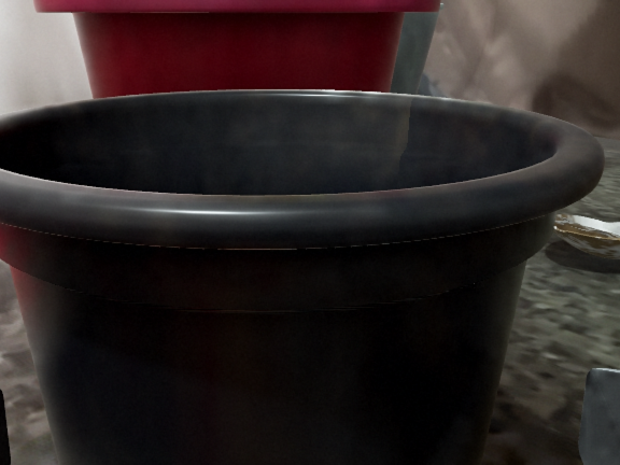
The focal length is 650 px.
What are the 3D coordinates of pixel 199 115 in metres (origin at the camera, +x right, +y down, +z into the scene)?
(-0.024, -0.025, 0.140)

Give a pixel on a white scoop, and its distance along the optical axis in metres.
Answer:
[586,228], 0.283 metres

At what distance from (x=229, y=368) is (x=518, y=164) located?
0.212 feet

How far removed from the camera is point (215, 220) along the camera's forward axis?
0.057 metres

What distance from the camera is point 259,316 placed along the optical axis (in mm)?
68

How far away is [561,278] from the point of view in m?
0.276

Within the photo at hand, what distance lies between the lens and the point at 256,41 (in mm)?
190

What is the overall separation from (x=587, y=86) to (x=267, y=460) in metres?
0.529

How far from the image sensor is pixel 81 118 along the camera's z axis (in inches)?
4.81

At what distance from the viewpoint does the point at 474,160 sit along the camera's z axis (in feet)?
0.405

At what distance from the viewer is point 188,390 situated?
7.3cm

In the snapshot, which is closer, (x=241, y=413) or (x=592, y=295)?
(x=241, y=413)

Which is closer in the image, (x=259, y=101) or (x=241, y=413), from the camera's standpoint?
(x=241, y=413)

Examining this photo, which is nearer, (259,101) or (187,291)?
(187,291)

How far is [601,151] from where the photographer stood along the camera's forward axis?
0.084m

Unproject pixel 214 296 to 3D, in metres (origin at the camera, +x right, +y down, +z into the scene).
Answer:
(-0.010, 0.006, 0.065)

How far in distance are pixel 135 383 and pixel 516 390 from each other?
0.481 ft
